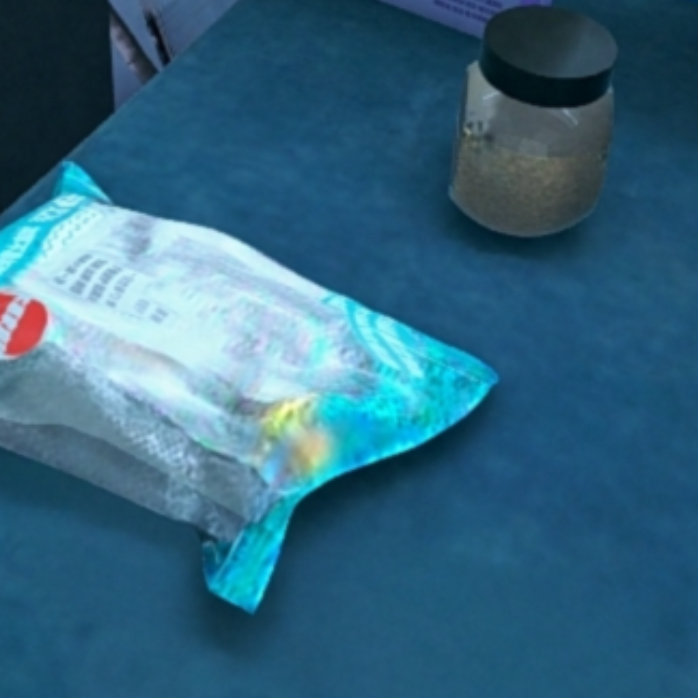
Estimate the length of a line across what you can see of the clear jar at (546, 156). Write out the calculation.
Actual size: about 7.5 cm
Edge pixels: (454, 140), (607, 168)
Apparent size = sqrt((607 - 454)^2 + (168 - 140)^2) = 156 px
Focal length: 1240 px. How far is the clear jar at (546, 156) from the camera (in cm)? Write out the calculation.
Depth = focal length * actual size / apparent size = 1240 * 7.5 / 156 = 59.6 cm
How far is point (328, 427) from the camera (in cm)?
48.8
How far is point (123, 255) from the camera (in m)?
0.532
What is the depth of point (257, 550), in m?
0.457
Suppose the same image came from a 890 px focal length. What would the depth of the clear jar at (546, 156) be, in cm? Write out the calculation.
Depth = focal length * actual size / apparent size = 890 * 7.5 / 156 = 42.8 cm
